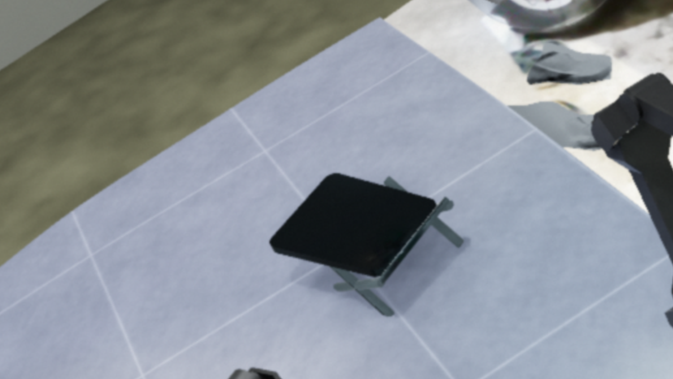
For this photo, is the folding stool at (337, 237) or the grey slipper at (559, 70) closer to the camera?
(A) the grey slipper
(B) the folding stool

(B)

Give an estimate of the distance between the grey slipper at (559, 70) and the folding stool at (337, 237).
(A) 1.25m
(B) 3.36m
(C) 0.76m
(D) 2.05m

(C)

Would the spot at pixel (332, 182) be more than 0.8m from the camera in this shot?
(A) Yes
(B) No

(A)

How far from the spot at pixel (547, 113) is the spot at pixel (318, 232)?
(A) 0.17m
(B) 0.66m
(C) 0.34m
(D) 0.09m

(B)

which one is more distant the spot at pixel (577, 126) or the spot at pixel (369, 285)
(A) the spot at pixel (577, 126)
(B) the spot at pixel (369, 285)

(A)

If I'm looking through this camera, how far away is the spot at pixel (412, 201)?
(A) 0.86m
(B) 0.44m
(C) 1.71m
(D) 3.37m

(C)

